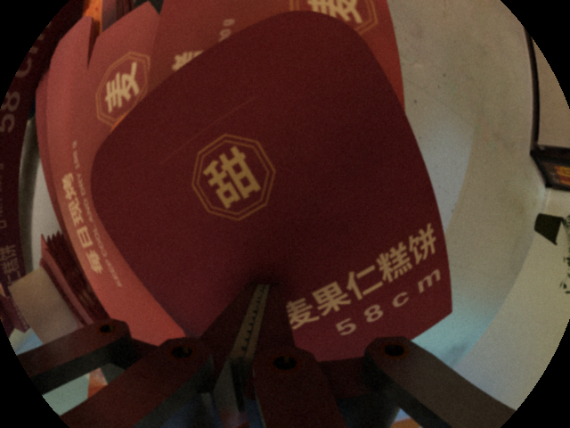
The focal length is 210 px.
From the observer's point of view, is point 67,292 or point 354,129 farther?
point 67,292

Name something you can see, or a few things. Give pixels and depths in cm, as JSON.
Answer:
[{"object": "flat maroon sleeves", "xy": [80, 319], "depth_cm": 11.5}]

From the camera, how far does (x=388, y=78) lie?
0.229 ft

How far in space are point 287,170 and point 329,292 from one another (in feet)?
0.194

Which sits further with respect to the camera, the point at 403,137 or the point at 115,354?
the point at 403,137

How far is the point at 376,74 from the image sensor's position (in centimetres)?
6.8

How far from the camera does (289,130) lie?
0.075 metres

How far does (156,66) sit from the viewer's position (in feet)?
0.219

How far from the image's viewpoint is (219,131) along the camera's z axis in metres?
0.074

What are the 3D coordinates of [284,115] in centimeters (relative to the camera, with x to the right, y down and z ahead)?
(0.0, -3.7, 7.3)

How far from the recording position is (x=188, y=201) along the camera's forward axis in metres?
0.081

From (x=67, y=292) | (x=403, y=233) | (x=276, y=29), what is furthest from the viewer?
(x=67, y=292)

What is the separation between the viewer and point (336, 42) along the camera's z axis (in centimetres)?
6.4

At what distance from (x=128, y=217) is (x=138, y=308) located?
6.6 centimetres

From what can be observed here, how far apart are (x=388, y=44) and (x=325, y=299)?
0.125 m

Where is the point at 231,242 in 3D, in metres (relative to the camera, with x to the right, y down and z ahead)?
(-0.023, 0.012, 0.086)

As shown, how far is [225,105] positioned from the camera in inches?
2.82

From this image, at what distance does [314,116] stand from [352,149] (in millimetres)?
19
